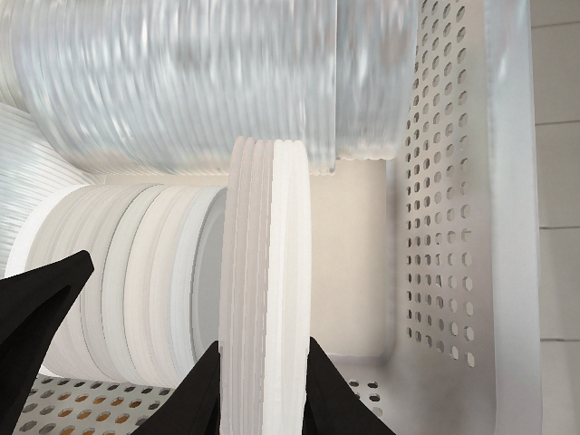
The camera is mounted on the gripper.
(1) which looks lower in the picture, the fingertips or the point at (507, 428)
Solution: The point at (507, 428)
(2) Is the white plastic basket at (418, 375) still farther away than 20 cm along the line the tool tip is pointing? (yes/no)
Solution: No
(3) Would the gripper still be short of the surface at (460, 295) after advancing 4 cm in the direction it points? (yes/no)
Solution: Yes
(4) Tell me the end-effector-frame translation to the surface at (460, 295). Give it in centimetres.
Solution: right 9.6, down 3.0, forward 6.6
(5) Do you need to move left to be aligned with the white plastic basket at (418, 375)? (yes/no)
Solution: No
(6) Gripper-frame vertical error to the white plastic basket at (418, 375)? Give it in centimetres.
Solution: down 9.6
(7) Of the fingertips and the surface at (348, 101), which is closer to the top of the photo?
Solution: The surface at (348, 101)
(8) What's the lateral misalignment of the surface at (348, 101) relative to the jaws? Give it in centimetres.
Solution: right 4.2
